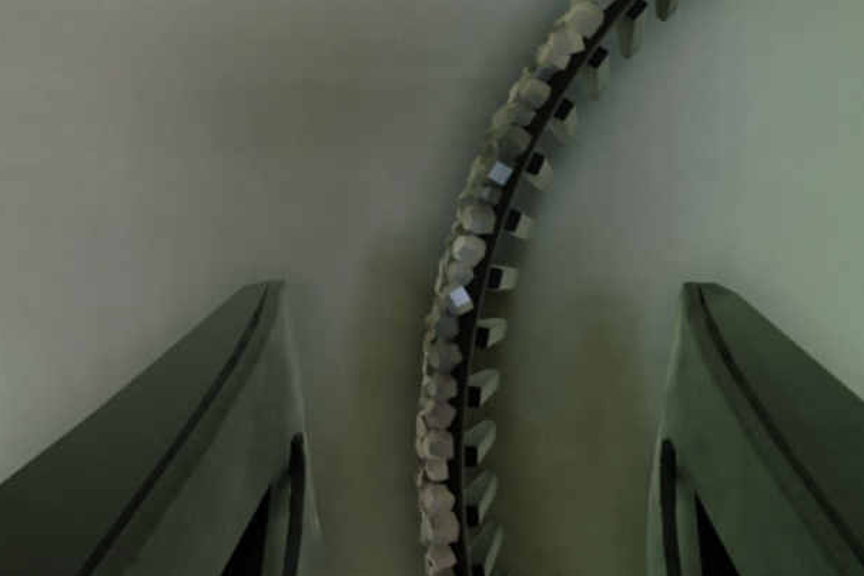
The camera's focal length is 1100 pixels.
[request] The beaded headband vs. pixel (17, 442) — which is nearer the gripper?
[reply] beaded headband
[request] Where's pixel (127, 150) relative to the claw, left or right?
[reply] left
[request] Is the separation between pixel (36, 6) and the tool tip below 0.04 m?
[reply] no
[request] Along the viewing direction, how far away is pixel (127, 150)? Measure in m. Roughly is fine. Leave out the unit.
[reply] 0.11
